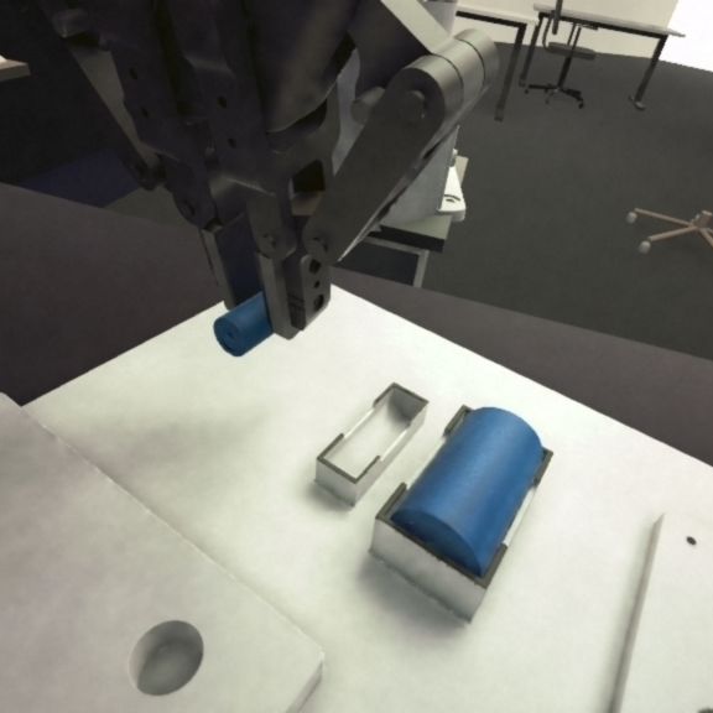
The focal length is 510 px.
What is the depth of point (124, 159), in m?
0.153
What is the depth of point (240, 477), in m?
0.188
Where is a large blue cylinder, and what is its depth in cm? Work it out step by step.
Pixel: (456, 494)
Edge pixels: (435, 456), (517, 509)
Span in the image = √((517 − 435)² + (509 − 456)²) = 98 px
Real span ≈ 3.1 cm
Depth = focal length × real span ÷ span in the image = 510 × 3.1 ÷ 98 = 16.1 cm
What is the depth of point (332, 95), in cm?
13.1
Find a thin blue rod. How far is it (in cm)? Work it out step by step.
Pixel: (254, 321)
Edge pixels: (219, 343), (266, 315)
Span in the image = √((266 − 219)² + (343 − 315)²) = 55 px
Real span ≈ 1.8 cm
Depth = focal length × real span ÷ span in the image = 510 × 1.8 ÷ 55 = 16.7 cm
